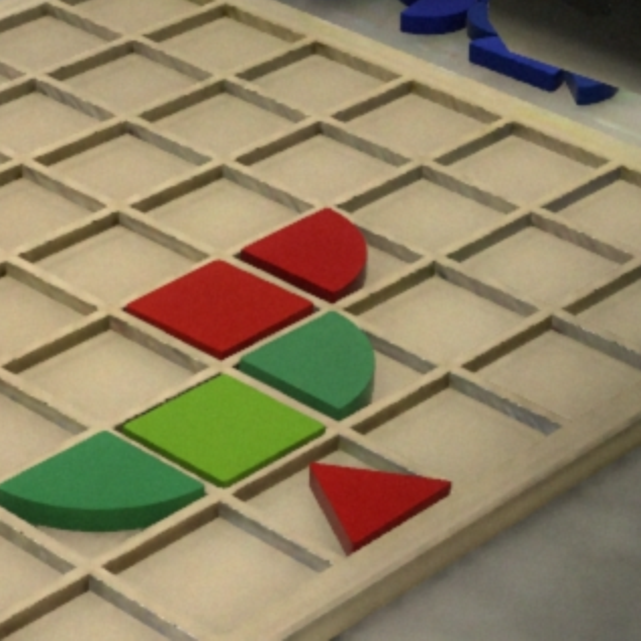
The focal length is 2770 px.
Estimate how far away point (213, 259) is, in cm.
53.1
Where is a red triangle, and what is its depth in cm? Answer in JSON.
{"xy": [381, 506], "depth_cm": 45.5}
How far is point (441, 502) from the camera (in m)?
0.460
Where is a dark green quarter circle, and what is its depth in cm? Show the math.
Pixel: (53, 490)
Edge pixels: (6, 481), (197, 481)
Apparent size = 197 − 6 = 191 px
True size ≈ 3.2 cm
Distance from the camera = focal length × true size / apparent size = 2770 × 3.2 / 191 = 46.4 cm
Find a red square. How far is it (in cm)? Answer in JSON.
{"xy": [219, 294], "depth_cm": 51.6}
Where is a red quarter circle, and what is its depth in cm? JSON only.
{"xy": [330, 247], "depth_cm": 53.3}
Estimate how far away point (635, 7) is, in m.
0.191
